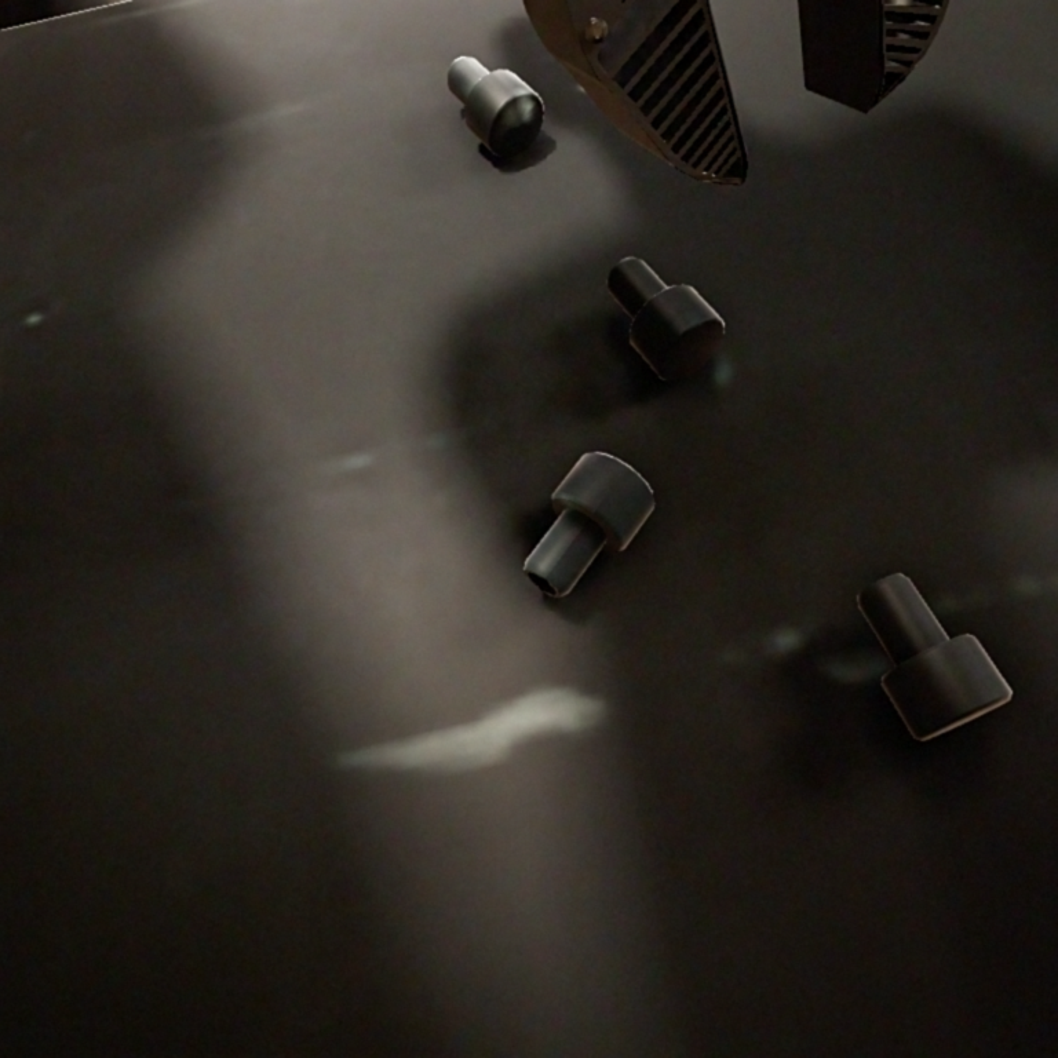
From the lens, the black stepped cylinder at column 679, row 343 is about 8 inches away.
